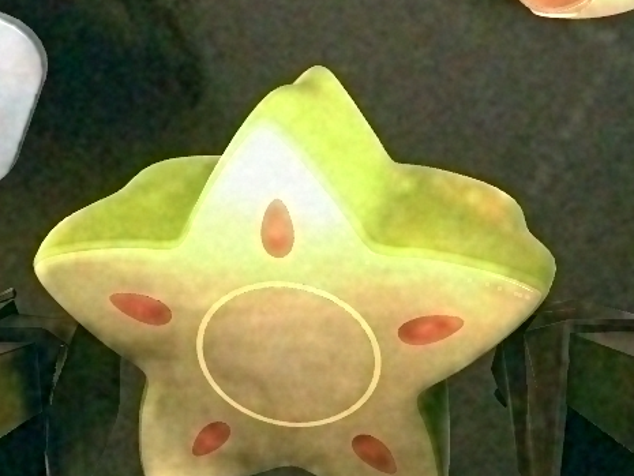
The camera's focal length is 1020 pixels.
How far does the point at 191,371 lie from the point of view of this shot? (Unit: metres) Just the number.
0.11

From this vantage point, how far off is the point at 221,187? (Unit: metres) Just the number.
0.09

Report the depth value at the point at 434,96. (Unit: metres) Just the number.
0.25

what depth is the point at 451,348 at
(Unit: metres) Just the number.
0.10

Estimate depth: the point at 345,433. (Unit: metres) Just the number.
0.11

